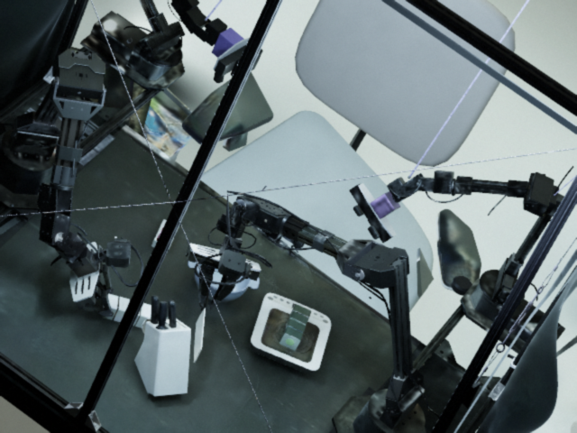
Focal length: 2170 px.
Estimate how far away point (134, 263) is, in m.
4.54
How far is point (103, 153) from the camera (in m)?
4.73
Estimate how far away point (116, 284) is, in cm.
447.7
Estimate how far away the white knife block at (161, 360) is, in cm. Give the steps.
True size ≈ 13.6 cm
Edges: (159, 396), (163, 330)
Apparent size = √((163 − 159)² + (396 − 330)²) = 66 px
Distance from the camera = focal length × true size / apparent size = 2170 × 13.6 / 66 = 447.2 cm
